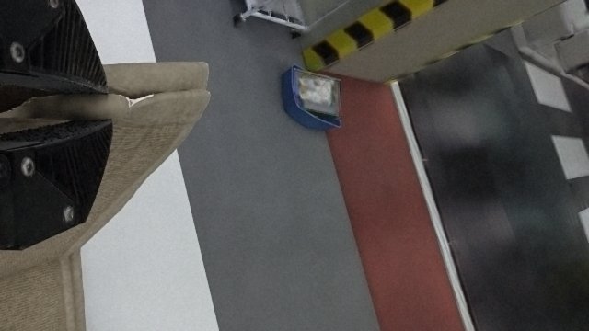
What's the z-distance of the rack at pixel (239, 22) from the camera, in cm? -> about 206.6 cm
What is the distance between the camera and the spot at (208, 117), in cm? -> about 180.9 cm
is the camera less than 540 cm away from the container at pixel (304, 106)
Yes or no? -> yes
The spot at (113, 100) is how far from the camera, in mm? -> about 194 mm
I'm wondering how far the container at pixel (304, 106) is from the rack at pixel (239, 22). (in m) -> about 0.430 m
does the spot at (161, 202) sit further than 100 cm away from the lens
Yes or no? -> no
